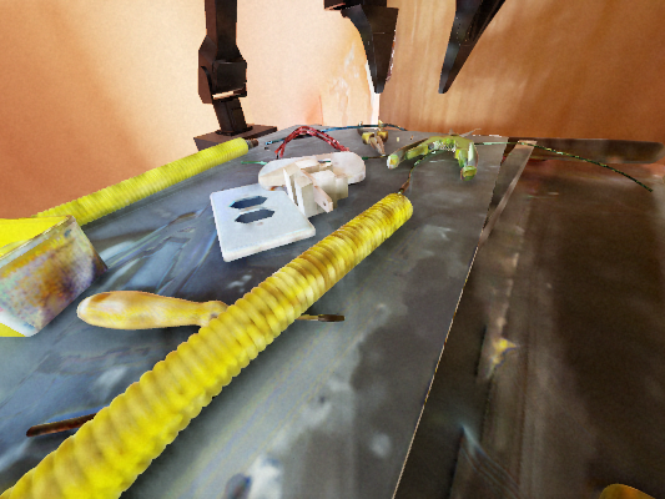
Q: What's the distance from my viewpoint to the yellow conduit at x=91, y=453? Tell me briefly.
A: That's 62 millimeters.
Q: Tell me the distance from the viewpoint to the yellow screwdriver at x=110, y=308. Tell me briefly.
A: Somewhere near 115 millimeters.
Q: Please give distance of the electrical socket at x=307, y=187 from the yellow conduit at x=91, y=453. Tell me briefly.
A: Best guess: 178 millimeters.
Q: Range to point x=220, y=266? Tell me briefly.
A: I'd say 166 millimeters.
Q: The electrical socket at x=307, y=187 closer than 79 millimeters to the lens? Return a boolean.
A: False
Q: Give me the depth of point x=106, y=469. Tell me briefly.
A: Estimated at 62 millimeters.
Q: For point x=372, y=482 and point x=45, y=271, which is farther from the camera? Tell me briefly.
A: Point x=45, y=271 is the more distant one.
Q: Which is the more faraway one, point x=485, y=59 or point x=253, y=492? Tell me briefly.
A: Farther: point x=485, y=59
